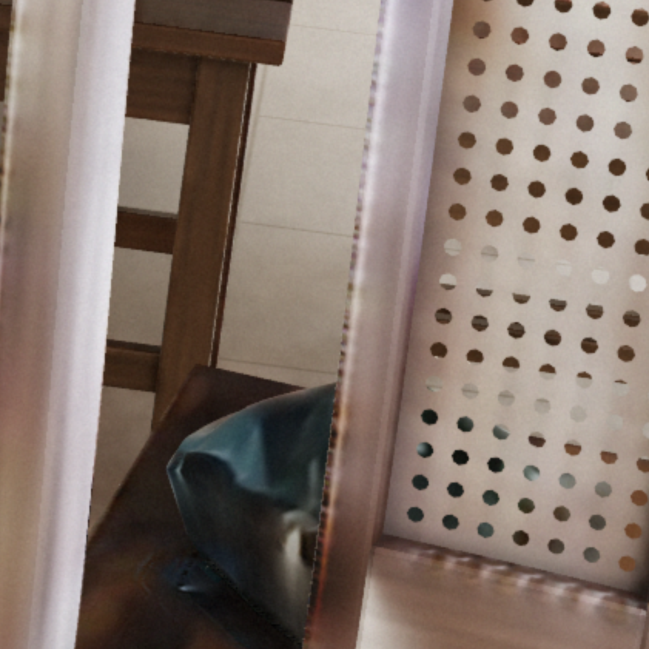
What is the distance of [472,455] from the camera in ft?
3.254

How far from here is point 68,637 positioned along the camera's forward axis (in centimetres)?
106.9

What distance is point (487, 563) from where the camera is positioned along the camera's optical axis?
1002mm

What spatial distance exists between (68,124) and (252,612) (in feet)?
1.032

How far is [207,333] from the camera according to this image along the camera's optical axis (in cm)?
216.8

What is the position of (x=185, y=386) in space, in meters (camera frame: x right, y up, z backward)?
(-0.073, -0.032, -1.424)

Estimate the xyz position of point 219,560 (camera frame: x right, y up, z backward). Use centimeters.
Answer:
(-4.6, -10.3, -118.6)

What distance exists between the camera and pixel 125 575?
1204 millimetres

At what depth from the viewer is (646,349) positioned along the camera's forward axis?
3.142 feet

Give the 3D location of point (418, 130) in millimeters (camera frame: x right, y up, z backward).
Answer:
(32, 67, -937)

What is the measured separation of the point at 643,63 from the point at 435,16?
0.235 feet

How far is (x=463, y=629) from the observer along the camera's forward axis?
100.9cm

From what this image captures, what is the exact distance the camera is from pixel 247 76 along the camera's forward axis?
2097 millimetres

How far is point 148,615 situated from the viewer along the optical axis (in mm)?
1169

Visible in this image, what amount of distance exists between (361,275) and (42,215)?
115mm

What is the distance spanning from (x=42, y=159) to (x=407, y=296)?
0.138 meters
